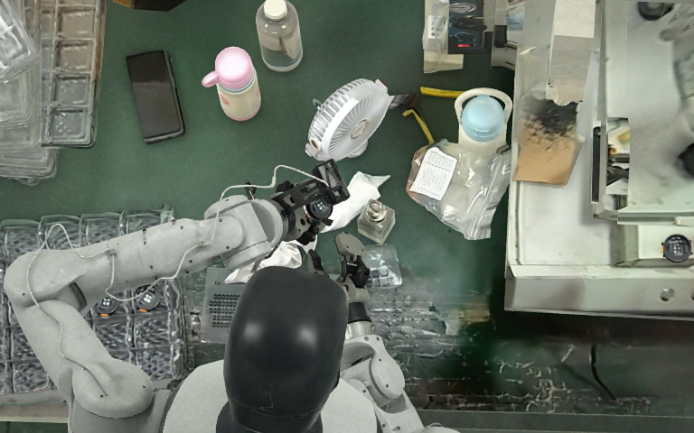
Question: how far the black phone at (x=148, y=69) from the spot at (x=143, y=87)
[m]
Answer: Roughly 0.03 metres in a straight line.

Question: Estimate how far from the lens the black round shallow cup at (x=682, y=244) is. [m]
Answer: Approximately 4.37 metres.

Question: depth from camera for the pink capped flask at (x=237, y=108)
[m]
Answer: Looks like 4.55 metres.

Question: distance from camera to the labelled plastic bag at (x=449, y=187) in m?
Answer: I'd estimate 4.52 metres.

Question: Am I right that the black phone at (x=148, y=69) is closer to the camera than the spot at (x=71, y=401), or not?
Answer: nope

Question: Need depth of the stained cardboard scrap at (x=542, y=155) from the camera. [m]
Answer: That's 4.42 metres.

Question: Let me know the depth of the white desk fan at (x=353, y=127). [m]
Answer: It's roughly 4.44 metres from the lens.

